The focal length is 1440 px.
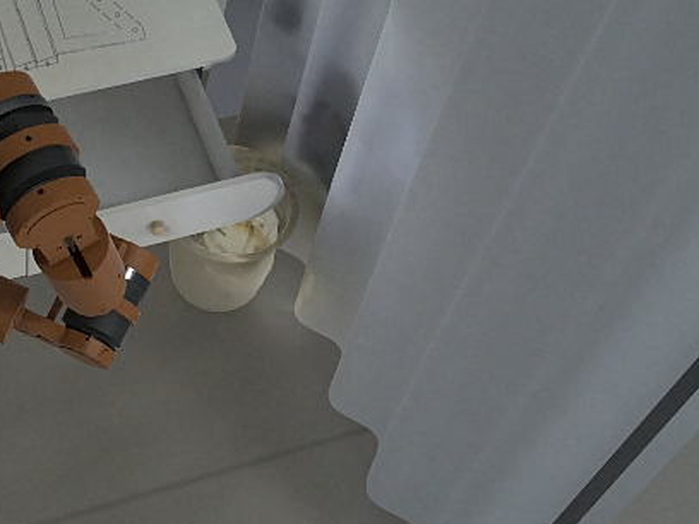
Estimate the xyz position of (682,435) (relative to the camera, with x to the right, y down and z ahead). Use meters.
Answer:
(0.438, 0.228, 1.960)

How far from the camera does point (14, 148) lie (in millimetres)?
1373

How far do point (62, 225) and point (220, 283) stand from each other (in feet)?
4.201

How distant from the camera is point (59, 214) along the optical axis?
1.386 metres

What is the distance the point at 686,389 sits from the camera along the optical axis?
1812 millimetres

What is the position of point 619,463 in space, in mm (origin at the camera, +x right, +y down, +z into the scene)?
(366, 273, 2020)

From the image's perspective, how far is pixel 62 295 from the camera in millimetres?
1554

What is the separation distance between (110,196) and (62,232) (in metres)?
0.752

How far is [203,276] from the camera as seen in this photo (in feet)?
8.792

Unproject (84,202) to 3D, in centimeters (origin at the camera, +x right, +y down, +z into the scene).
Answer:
(-25.9, -5.8, 139.9)

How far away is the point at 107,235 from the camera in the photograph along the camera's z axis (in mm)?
1503

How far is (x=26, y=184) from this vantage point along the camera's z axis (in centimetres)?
137.7

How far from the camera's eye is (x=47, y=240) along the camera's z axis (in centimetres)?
142.5

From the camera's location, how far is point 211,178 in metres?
2.220
